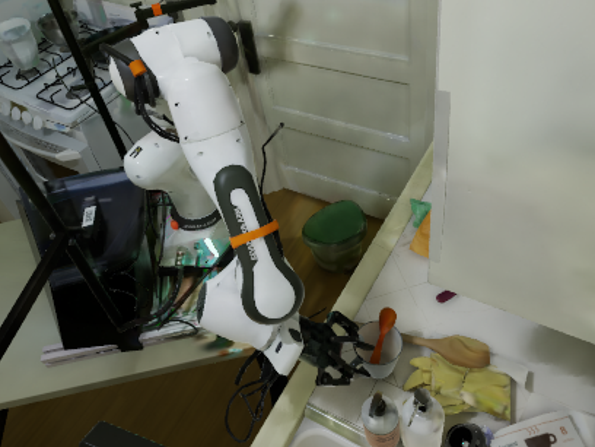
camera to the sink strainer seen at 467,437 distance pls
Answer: About 1.041 metres
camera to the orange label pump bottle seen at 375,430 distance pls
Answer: About 0.984 metres
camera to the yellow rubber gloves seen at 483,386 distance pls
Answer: About 1.082 metres
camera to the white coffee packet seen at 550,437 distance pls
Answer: About 1.017 metres
